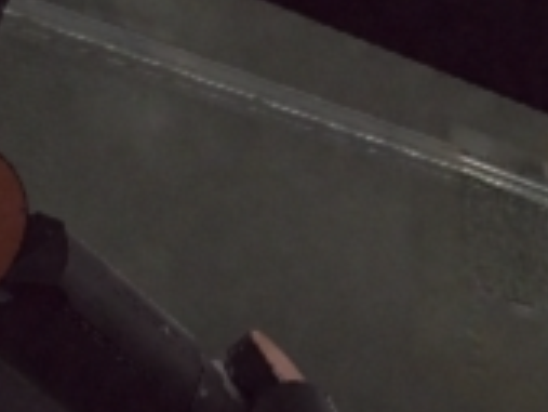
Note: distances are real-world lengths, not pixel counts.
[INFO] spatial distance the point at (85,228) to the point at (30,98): 0.9 ft.
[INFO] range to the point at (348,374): 9.3 ft.
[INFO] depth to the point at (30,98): 10.1 ft.
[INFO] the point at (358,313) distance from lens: 9.7 ft.
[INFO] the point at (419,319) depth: 9.9 ft.
